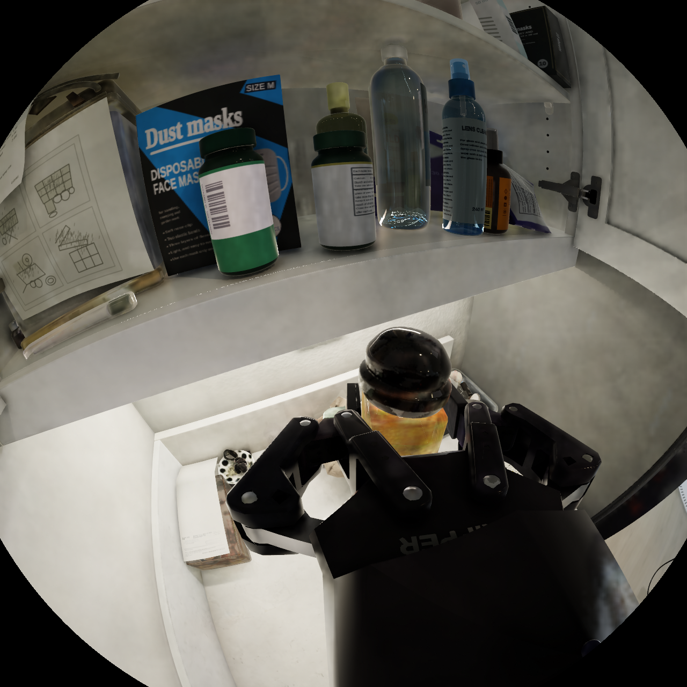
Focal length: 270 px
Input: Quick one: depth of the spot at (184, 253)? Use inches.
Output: 8.1 inches.
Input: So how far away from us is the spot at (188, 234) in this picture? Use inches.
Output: 7.8 inches.
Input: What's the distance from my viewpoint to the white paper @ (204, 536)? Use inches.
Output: 15.6 inches.
